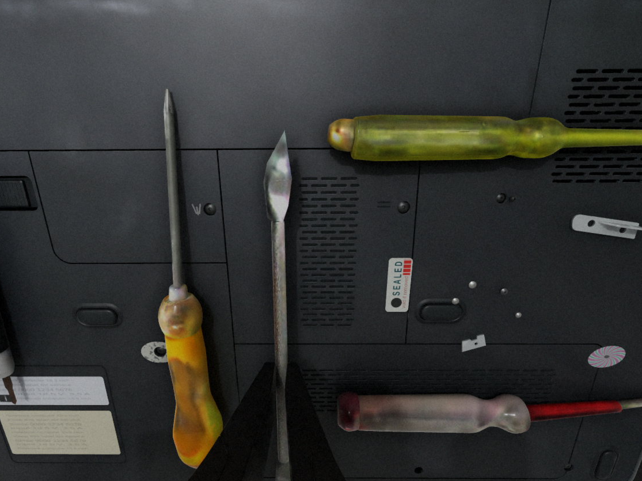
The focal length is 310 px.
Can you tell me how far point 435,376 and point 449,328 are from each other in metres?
0.026

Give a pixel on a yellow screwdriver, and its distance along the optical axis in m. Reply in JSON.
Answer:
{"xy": [186, 319], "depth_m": 0.118}

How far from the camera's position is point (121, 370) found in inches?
5.55

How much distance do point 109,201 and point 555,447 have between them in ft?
0.774

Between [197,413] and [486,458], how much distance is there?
145 millimetres

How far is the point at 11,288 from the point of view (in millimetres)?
127

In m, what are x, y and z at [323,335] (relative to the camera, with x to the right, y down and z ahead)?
(0.000, 0.042, 0.139)

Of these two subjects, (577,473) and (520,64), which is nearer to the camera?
(520,64)

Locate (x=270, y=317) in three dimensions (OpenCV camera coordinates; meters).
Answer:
(-0.023, 0.034, 0.136)

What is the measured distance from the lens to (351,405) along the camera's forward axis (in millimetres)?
136

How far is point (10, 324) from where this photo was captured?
0.132 meters

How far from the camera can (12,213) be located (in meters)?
0.118

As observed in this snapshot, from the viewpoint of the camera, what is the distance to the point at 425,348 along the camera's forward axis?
14.3 centimetres

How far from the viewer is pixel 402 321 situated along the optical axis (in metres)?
0.138

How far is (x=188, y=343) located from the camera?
0.122 metres

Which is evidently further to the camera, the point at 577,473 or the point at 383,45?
the point at 577,473

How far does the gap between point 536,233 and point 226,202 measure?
123 mm

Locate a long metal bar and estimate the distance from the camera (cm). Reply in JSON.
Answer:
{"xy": [276, 183], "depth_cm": 10.3}

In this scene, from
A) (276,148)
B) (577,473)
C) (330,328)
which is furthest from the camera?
(577,473)
